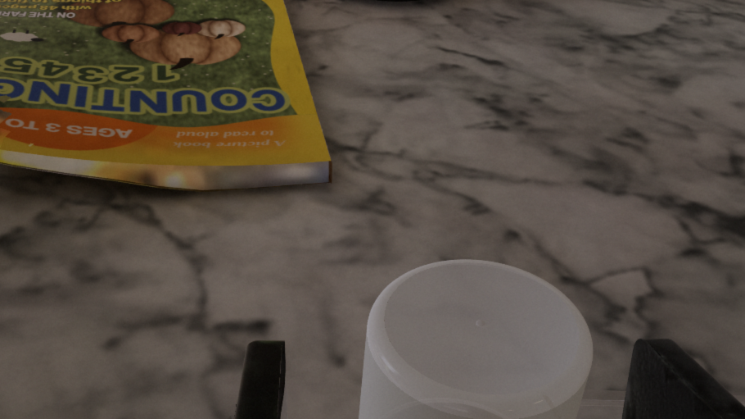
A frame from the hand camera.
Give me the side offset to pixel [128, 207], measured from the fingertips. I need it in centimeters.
Maybe 8.5 centimeters left.
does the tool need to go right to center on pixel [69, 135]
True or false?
false
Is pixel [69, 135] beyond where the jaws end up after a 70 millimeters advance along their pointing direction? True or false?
true
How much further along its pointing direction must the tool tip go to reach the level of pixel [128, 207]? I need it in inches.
Something like 4.8 inches.
